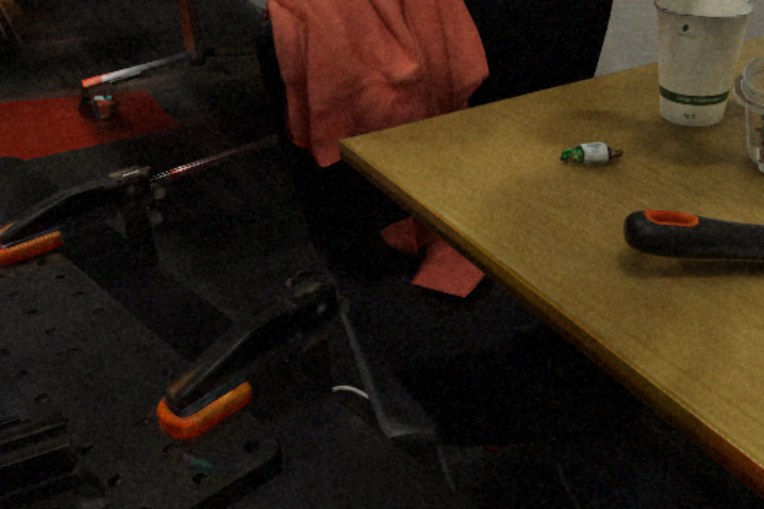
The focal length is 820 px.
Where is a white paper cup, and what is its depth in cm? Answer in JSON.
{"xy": [711, 55], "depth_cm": 73.2}
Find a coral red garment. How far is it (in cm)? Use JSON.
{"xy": [350, 65], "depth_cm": 93.9}
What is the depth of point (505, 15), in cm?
108.1
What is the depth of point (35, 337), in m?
0.440
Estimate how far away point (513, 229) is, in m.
0.604
